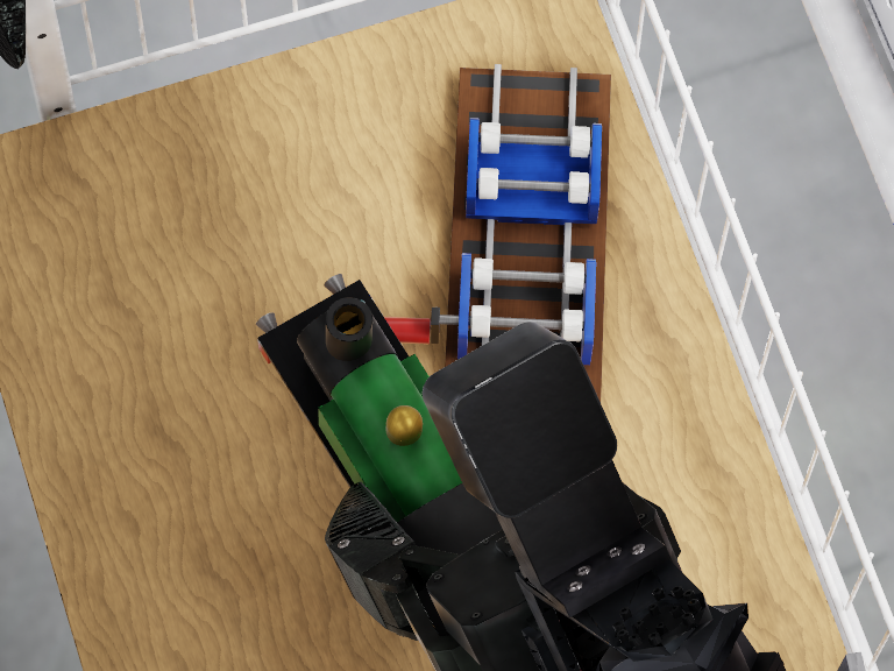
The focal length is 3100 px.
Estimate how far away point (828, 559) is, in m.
1.305
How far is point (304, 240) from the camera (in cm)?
133.3
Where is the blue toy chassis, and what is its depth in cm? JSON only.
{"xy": [517, 177], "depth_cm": 132.3}
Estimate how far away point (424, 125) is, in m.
1.352
